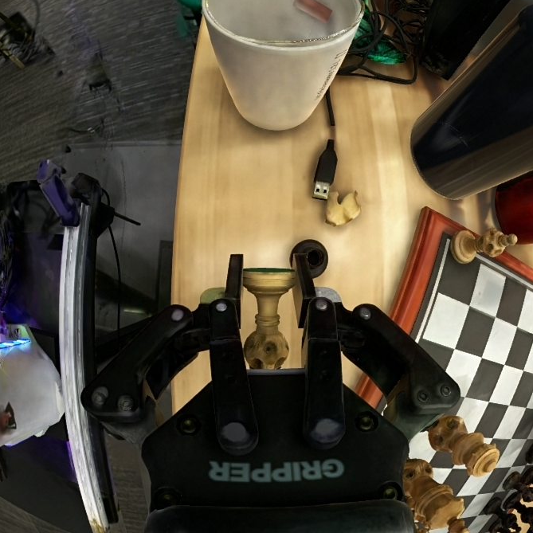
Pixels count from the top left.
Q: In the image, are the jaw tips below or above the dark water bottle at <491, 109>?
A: Below.
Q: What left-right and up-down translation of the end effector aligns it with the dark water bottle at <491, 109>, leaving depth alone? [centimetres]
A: 13.7 cm to the right, 9.9 cm up.
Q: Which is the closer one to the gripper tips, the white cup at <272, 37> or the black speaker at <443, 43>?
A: The white cup.
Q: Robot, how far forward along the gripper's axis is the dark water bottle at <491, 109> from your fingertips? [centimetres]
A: 1.6 cm.
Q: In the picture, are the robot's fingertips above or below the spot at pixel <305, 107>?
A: Below.
